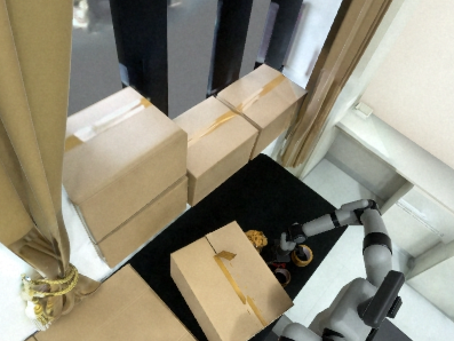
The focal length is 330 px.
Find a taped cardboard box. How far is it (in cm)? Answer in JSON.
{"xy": [276, 112], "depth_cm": 163.5}
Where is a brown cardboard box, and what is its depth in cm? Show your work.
Pixel: (229, 316)
Edge pixels: (195, 240), (257, 332)
Size in the image = sqrt((257 - 195)^2 + (332 - 240)^2) = 111 px
Actual size ≈ 41.2 cm
Depth = focal length * actual size / size in the image = 330 * 41.2 / 111 = 122.5 cm
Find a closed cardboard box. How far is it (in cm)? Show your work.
Pixel: (125, 166)
Edge pixels: (82, 110), (150, 201)
Size in the image = sqrt((150 - 82)^2 + (201 - 110)^2) = 114 px
Actual size ≈ 37.6 cm
Depth = focal length * actual size / size in the image = 330 * 37.6 / 114 = 108.8 cm
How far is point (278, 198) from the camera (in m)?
1.797
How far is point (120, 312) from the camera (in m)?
1.319
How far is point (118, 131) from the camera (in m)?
1.066
